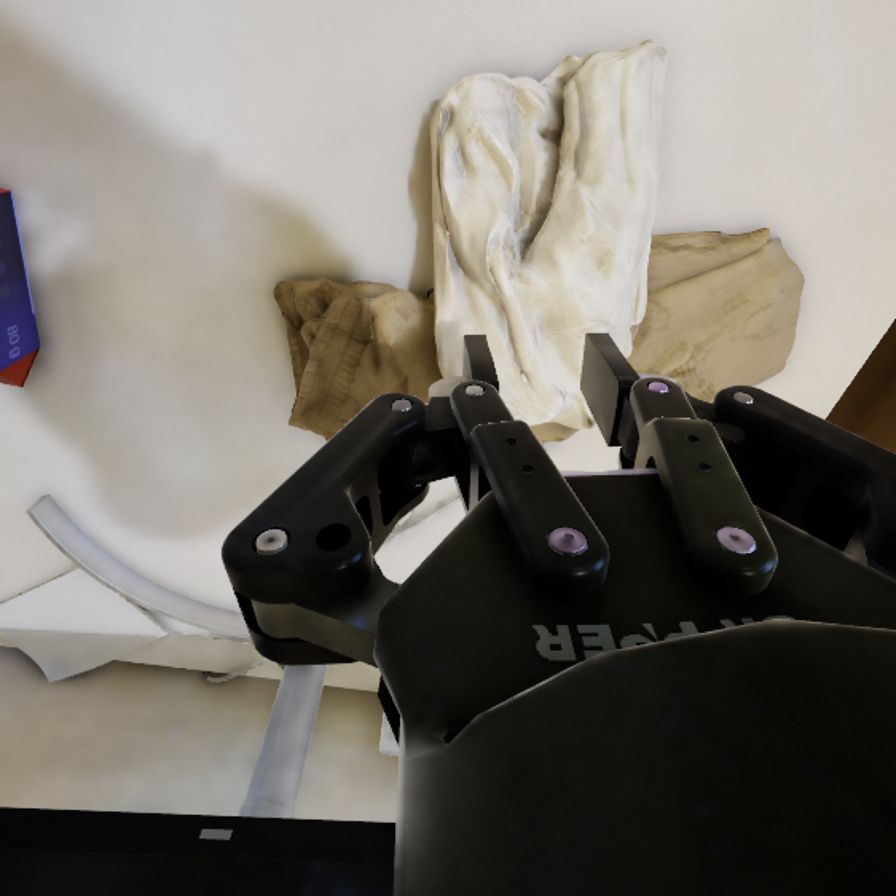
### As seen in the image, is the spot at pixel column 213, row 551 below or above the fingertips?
below

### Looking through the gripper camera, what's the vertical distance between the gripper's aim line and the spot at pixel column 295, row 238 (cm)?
0.3 cm up

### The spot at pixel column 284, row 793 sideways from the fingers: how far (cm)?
16.4 cm left

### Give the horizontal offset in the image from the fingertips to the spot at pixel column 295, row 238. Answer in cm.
12.2 cm left

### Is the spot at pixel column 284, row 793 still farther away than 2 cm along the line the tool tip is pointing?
yes

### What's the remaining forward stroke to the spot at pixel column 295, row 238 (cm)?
17.6 cm

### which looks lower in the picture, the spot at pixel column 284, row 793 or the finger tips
the spot at pixel column 284, row 793

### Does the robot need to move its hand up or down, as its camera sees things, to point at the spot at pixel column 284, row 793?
down

